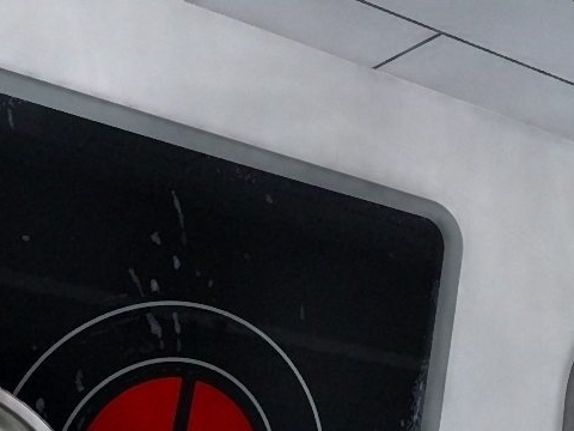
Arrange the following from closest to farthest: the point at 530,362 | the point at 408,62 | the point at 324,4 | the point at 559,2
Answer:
the point at 559,2 → the point at 324,4 → the point at 408,62 → the point at 530,362

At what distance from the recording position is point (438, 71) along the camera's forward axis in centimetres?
25.6

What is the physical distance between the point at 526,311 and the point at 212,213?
0.12 metres

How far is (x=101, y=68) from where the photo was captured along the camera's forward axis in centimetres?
22.5

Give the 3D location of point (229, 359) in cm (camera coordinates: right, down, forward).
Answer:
(-1.6, 3.9, 22.7)

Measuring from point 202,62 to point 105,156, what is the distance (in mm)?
41

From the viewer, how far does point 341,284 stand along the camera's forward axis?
24.4 cm

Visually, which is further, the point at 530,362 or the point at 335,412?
the point at 530,362

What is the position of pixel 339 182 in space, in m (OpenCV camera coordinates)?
(0.015, -0.010, 0.248)

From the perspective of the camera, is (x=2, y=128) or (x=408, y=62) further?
(x=408, y=62)

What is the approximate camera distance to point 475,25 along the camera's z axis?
0.733 feet

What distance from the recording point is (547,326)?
0.28 meters

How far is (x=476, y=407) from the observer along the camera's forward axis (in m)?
0.27

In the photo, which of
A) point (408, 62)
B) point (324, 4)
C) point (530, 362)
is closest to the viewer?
point (324, 4)

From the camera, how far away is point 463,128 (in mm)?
275

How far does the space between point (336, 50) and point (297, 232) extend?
58mm

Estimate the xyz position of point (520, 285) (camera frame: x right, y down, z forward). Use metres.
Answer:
(0.077, 0.023, 0.278)

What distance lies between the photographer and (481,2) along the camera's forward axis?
211mm

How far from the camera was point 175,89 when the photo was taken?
0.766 ft

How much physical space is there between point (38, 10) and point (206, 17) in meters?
0.05

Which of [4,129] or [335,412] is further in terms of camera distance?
[335,412]

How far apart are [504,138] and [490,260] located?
4.2cm

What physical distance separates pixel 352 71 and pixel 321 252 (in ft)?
0.19
